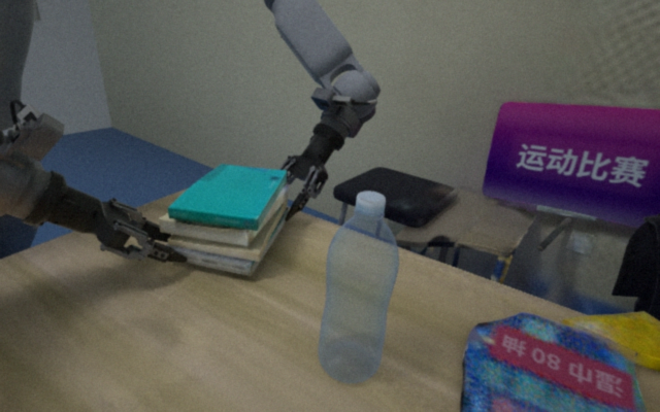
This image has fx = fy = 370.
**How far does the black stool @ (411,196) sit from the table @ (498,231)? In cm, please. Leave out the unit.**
33.6

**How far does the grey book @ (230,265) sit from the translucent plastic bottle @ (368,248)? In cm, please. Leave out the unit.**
27.9

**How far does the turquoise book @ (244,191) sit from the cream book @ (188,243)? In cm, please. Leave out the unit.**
11.7

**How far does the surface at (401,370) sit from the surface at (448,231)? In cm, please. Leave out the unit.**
96.8

